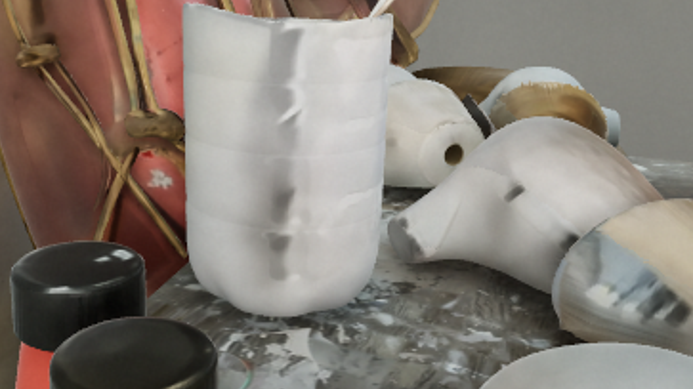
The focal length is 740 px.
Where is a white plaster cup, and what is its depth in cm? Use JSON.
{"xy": [258, 107], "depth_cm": 31.0}
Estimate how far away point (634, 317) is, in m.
0.296
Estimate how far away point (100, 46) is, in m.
0.581
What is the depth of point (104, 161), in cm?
57.9
